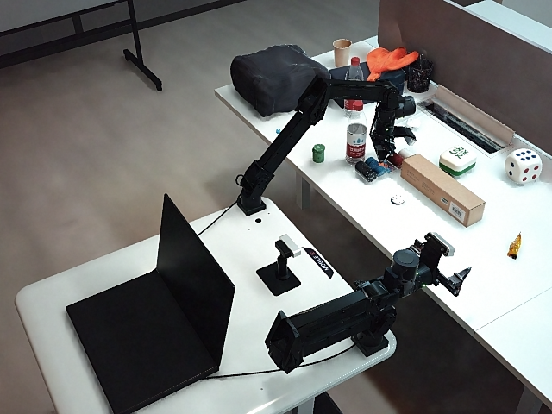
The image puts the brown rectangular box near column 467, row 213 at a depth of 196 cm.
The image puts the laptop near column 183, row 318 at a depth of 173 cm.
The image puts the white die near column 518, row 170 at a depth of 209 cm.
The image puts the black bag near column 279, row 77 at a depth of 238 cm.
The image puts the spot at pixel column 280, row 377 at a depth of 161 cm.
